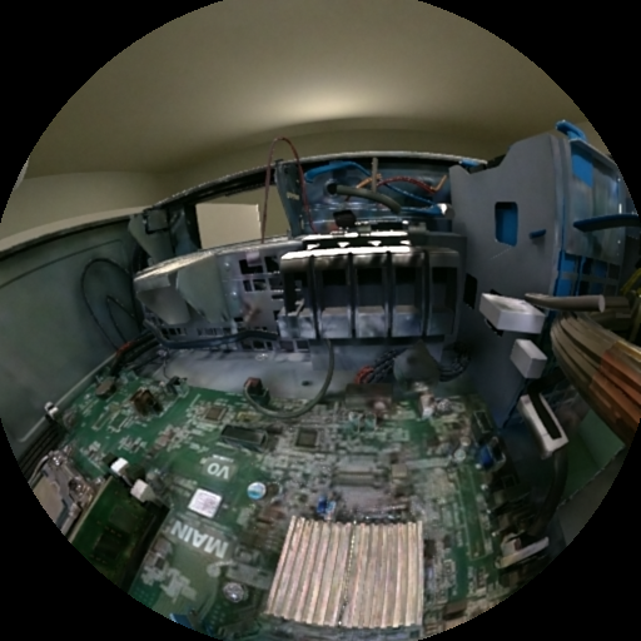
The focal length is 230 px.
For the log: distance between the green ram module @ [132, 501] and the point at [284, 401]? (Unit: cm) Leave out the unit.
9.8
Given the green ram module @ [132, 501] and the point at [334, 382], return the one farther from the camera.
point at [334, 382]
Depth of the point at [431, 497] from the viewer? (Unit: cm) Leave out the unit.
6.4
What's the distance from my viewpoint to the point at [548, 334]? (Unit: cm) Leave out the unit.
6.7
